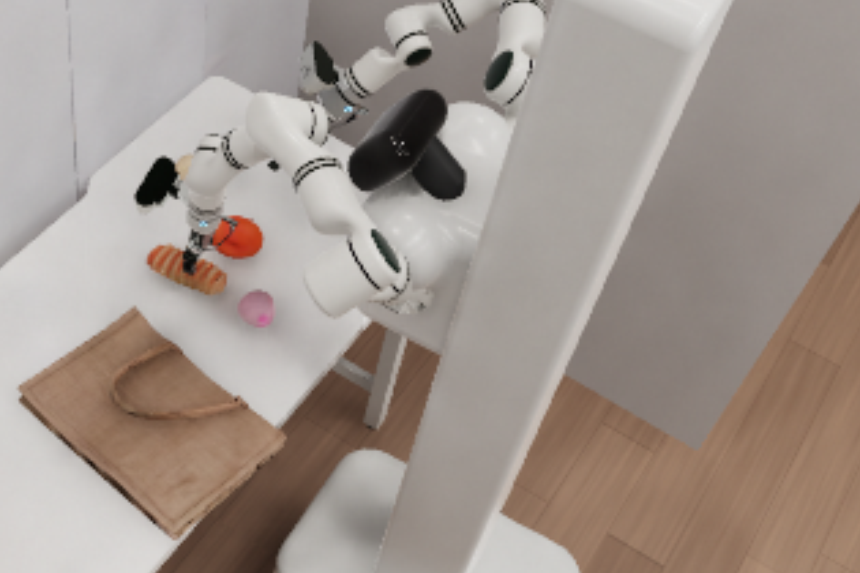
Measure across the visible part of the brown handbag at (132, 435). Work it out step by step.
True size ≈ 25.4 cm
Edges: (98, 474), (196, 366)
Size in the image = √((196 − 98)² + (474 − 366)²) = 146 px
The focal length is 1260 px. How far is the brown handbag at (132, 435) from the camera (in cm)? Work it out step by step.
Depth = focal length × true size ÷ size in the image = 1260 × 25.4 ÷ 146 = 219.2 cm
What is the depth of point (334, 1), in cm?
282.9
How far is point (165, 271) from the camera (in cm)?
225.3
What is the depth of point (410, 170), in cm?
174.1
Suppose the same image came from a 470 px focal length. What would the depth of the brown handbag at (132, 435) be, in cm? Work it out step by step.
Depth = focal length × true size ÷ size in the image = 470 × 25.4 ÷ 146 = 81.8 cm
